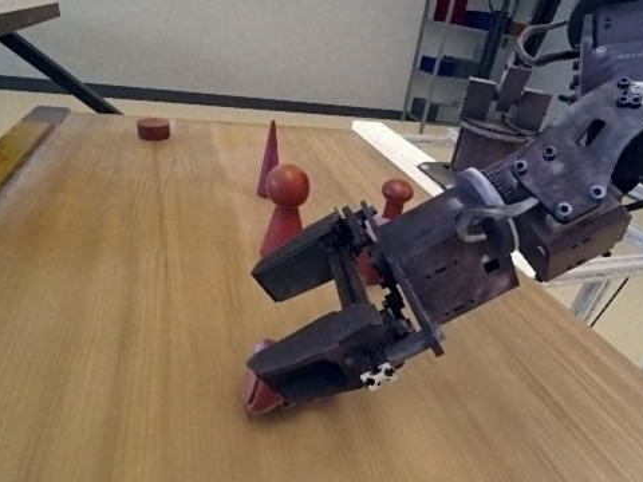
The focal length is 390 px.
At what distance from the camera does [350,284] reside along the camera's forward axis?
0.17 metres

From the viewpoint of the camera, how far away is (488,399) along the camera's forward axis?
212 mm

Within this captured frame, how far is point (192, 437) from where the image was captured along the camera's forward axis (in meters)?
0.18

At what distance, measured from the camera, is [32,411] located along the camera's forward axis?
0.19 m

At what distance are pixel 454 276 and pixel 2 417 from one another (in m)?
0.20

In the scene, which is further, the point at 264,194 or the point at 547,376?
the point at 264,194

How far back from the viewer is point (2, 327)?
0.745 feet

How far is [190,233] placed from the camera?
329 millimetres

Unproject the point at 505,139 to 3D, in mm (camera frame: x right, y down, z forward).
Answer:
(233, -128, 477)

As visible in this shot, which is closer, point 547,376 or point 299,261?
point 299,261

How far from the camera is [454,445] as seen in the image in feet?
0.61

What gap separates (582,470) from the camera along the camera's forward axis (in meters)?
0.18

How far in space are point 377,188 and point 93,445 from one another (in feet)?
1.18

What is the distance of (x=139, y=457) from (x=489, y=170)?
18.7cm

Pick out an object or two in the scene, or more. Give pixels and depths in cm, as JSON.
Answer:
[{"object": "short red cylinder", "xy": [157, 129], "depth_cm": 49.7}]

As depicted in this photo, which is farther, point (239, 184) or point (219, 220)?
point (239, 184)

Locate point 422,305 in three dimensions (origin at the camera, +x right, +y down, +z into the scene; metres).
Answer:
(0.043, 0.028, 0.163)

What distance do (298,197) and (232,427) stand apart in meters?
0.15
